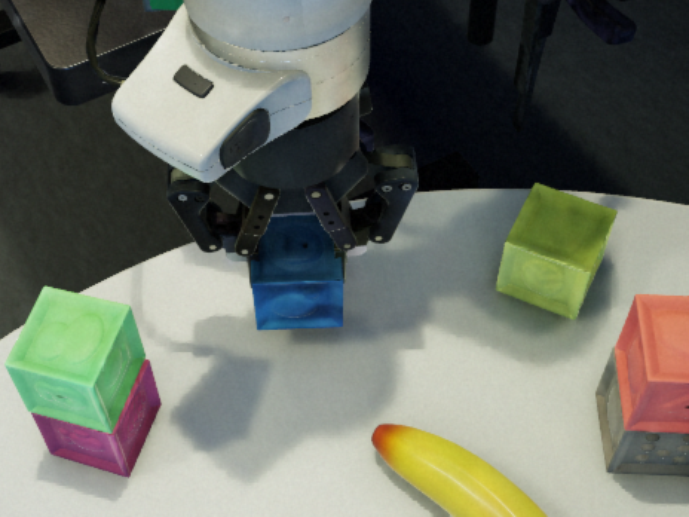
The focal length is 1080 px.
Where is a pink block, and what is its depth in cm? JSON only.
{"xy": [137, 413], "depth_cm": 64.7}
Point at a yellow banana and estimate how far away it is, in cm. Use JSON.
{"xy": [443, 461], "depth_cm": 60.3}
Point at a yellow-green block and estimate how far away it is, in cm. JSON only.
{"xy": [565, 238], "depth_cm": 67.1}
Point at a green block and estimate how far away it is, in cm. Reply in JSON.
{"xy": [60, 372], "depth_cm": 58.2}
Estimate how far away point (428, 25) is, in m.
1.951
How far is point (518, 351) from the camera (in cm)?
68.2
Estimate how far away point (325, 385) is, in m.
0.680
